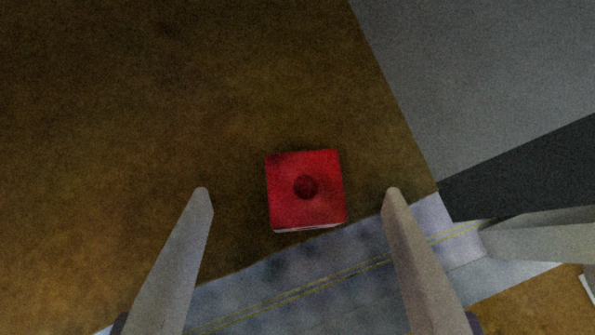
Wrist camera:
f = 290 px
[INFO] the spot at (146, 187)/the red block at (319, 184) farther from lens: the spot at (146, 187)
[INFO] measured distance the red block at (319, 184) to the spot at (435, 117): 72 mm
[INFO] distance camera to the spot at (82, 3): 190 mm
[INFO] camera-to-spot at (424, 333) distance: 89 mm
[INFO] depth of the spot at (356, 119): 176 mm
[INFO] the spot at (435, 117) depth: 149 mm
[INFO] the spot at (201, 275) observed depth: 150 mm
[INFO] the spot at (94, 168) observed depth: 162 mm
